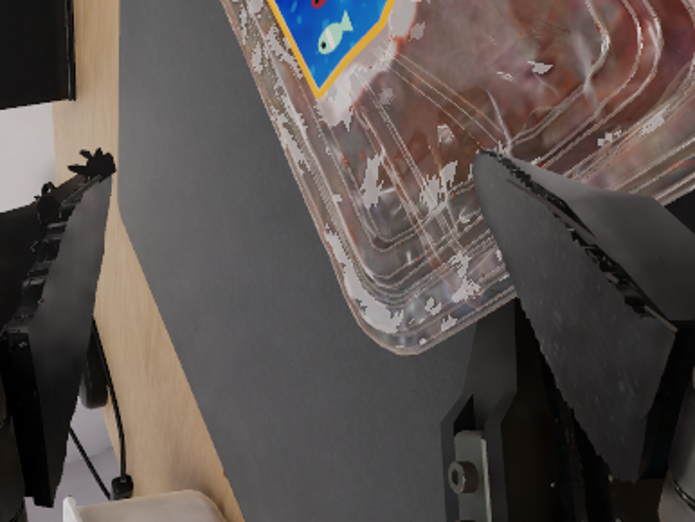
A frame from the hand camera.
farther object (the surface at (501, 404) | the surface at (117, 384)) = The surface at (117, 384).
farther object (the surface at (189, 179) | the surface at (294, 425)) = The surface at (189, 179).
farther object (the surface at (92, 191) | the surface at (658, 371)) = The surface at (92, 191).
the surface at (148, 85) depth from viewpoint = 18.2 inches.
est. distance the surface at (658, 371) to the surface at (148, 85) = 16.7 inches.
